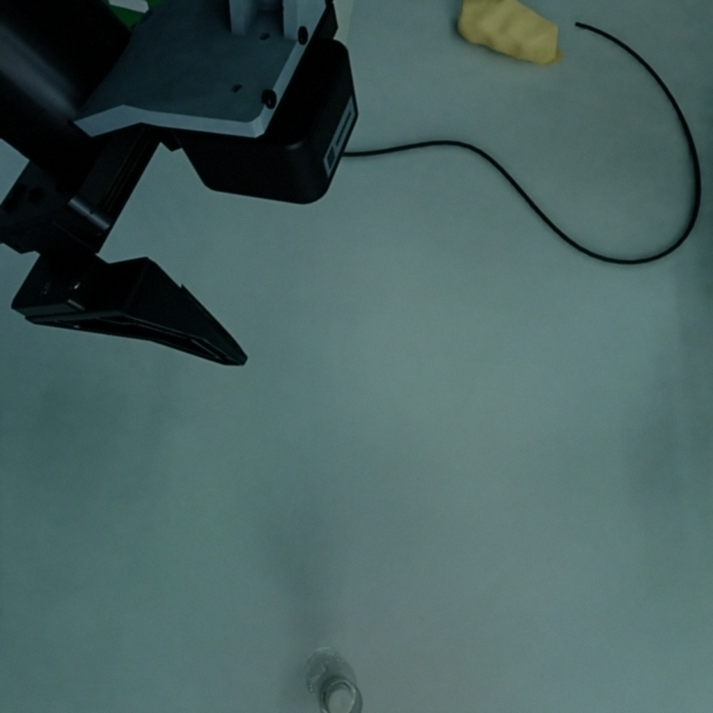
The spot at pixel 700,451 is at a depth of 51.9cm.
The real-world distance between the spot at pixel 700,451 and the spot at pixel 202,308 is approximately 48.6cm.
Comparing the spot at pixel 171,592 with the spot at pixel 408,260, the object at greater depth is the spot at pixel 408,260.
